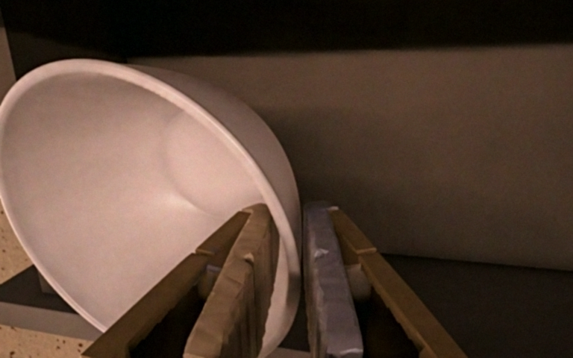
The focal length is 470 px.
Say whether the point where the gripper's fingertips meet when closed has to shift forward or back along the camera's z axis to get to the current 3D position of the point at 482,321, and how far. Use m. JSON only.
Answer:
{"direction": "forward", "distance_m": 0.086}

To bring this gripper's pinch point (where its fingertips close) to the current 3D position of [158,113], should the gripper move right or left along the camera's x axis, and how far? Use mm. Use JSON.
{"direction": "left", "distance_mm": 59}

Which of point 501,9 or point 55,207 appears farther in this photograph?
point 501,9

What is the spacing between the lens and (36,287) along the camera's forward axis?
32.0 centimetres

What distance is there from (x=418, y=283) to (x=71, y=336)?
0.730 feet

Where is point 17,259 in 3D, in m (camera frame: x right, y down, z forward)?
(-0.749, 0.223, 1.304)

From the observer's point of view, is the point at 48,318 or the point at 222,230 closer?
the point at 222,230

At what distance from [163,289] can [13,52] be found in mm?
220

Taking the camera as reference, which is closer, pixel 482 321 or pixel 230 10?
pixel 482 321

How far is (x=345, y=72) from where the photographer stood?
0.312 m

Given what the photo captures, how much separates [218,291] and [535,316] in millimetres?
227

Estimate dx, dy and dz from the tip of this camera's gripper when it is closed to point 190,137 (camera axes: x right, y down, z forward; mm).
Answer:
(-46, -35, 42)

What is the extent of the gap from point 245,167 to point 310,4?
8.14 inches

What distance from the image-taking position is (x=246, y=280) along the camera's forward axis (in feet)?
0.368

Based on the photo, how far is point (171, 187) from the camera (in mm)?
233

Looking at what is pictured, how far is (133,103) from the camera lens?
19.8cm

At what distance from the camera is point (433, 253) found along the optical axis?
0.332 m

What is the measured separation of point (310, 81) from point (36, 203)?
0.190 meters

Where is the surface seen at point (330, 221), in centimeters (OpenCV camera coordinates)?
(1.4, 1.3, 14.4)

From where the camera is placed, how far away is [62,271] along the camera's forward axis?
206 mm

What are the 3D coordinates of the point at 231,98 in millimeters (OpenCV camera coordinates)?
(-19, -28, 163)

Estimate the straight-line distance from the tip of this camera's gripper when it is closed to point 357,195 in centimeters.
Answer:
16.9

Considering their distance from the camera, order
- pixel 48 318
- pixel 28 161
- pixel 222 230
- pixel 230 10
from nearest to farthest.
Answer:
pixel 222 230
pixel 28 161
pixel 48 318
pixel 230 10

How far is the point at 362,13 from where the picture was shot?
0.976ft

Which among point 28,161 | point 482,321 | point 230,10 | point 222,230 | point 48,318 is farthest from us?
point 230,10

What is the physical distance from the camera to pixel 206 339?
0.090 m
